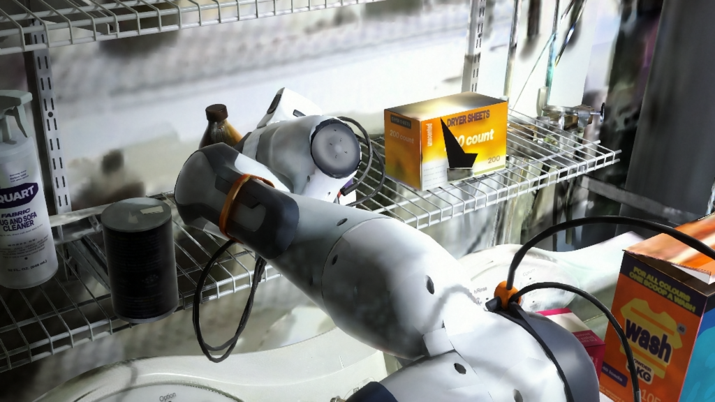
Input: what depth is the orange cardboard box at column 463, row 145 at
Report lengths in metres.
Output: About 1.38 metres
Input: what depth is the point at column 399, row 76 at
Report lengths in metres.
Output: About 1.63 metres
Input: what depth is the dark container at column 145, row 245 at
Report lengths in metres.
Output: About 1.00 metres
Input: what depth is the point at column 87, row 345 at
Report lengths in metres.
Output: About 1.45 metres
